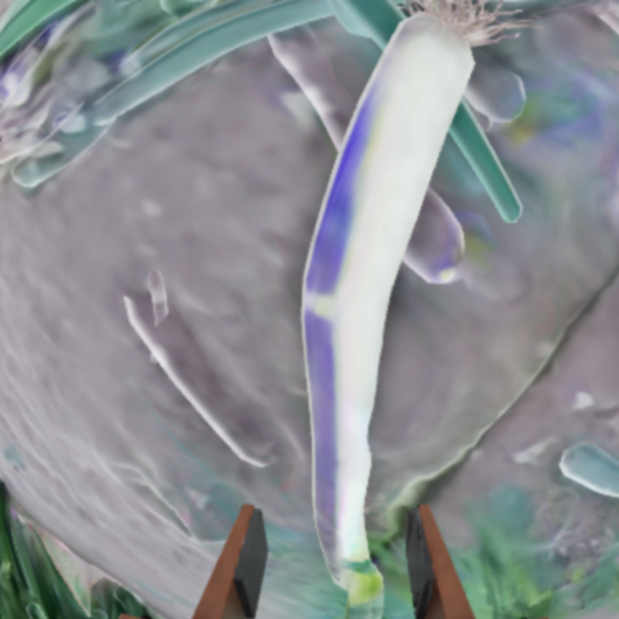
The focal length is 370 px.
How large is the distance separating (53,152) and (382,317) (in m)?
0.22

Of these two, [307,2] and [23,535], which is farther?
[23,535]

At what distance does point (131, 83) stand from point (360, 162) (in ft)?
0.44

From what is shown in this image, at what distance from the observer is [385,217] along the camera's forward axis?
126mm

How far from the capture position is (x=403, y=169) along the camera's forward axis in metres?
0.12

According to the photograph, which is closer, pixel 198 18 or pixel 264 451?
pixel 198 18

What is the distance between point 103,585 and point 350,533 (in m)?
0.52

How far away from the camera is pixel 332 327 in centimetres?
15.0

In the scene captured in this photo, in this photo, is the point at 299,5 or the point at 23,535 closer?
the point at 299,5

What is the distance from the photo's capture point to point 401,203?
0.12 metres

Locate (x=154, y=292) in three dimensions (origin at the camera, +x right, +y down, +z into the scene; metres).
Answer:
(-0.086, -0.010, 0.195)

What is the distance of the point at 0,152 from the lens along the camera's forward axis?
182mm

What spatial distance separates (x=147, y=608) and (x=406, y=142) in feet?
2.20

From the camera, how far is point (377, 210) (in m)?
0.12

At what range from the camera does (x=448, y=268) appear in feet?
0.49

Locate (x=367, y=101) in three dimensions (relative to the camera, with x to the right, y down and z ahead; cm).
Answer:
(1.8, -7.2, 11.4)

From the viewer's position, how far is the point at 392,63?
105mm
